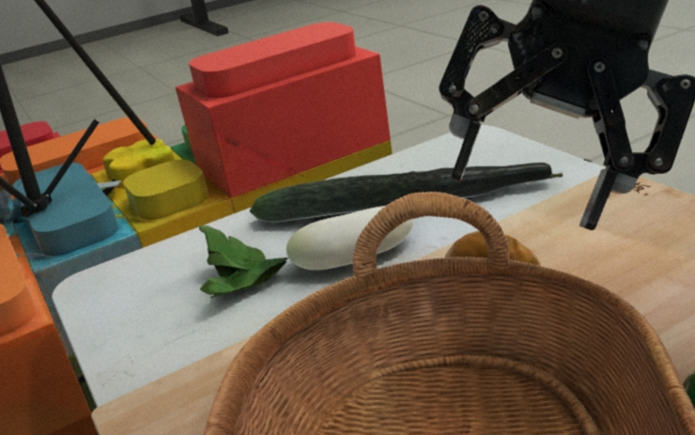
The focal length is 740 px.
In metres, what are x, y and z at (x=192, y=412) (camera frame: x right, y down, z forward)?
(-0.115, 0.144, 0.544)

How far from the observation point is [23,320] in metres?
0.921

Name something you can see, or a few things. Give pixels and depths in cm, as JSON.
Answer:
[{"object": "light stand", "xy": [34, 194], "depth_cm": 111.1}, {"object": "white radish", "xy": [335, 237], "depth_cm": 70.6}, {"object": "red block", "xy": [247, 89], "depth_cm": 113.2}]

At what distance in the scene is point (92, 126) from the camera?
1.138m

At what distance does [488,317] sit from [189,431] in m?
0.232

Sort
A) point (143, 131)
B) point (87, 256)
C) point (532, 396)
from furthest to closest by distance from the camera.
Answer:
point (143, 131) > point (87, 256) > point (532, 396)

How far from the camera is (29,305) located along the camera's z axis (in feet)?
3.050

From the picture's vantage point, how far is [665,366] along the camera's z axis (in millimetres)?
413

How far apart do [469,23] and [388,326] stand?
9.05 inches

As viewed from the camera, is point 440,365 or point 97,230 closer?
point 440,365

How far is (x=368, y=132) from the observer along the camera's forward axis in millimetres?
1251

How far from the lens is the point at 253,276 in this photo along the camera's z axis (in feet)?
2.327

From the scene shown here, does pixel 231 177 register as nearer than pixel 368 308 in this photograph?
No

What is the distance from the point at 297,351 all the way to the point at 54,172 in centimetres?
88.5

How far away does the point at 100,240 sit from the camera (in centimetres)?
109.4

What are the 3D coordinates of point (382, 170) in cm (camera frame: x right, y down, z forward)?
(4.4, -5.8, 91.8)

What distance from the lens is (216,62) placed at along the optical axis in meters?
1.146

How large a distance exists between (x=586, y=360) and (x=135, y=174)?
880 mm
